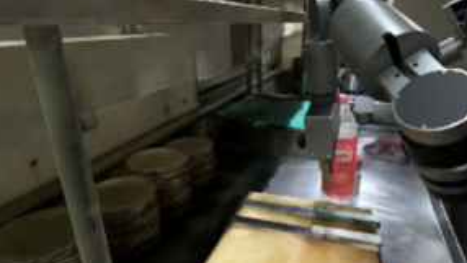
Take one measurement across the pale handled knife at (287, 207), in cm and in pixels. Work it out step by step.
Physical span ~ 30.2 cm
Edge pixels: (236, 200), (380, 222)
Span in pixels = sqrt((380 - 236)**2 + (222 - 200)**2) = 146 px
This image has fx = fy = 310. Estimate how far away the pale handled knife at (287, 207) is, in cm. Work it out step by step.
Depth = focal length * physical span / span in pixels = 310 * 30.2 / 146 = 64.1 cm
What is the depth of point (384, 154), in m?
1.03
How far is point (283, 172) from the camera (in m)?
0.96
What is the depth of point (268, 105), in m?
1.25
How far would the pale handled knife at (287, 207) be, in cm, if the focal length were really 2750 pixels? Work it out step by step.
Depth = focal length * physical span / span in pixels = 2750 * 30.2 / 146 = 568.8 cm
